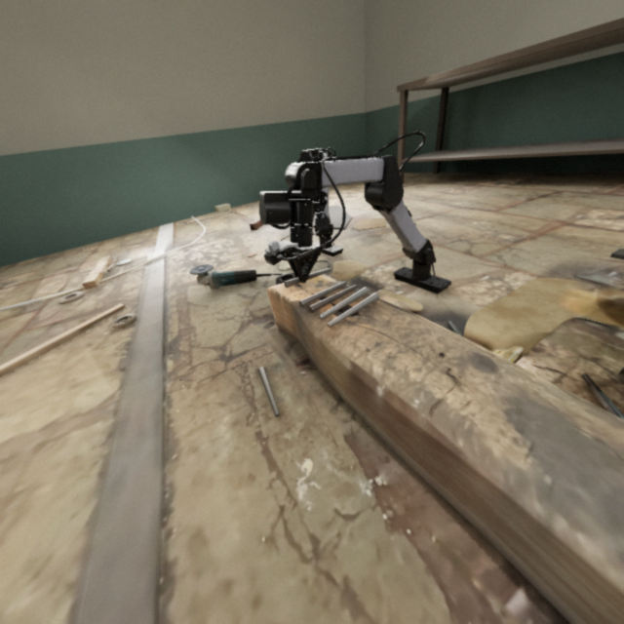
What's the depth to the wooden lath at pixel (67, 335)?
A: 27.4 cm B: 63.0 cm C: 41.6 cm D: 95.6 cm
D
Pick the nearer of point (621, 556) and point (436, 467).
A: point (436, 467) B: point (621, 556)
B
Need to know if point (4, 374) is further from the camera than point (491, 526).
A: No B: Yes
B
